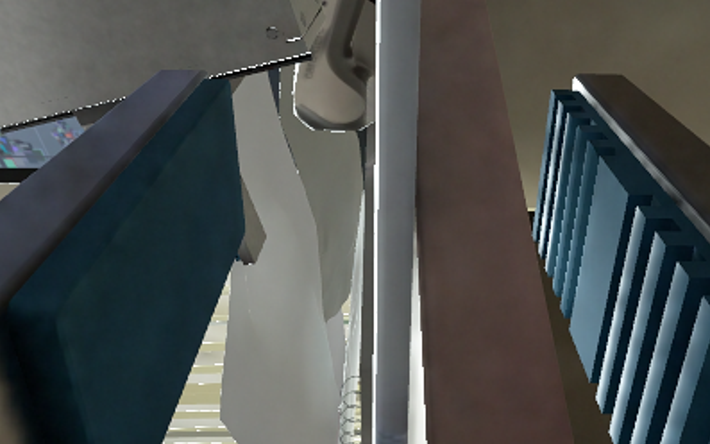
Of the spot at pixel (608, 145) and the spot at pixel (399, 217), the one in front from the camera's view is the spot at pixel (608, 145).
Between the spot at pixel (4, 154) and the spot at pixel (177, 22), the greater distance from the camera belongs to the spot at pixel (4, 154).
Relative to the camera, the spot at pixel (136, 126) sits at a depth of 62 mm.
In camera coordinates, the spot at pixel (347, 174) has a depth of 561 mm.
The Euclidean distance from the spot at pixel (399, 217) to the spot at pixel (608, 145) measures 76 mm.
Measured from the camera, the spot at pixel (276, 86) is 631 mm away.
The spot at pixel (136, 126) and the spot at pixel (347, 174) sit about 500 mm from each other.
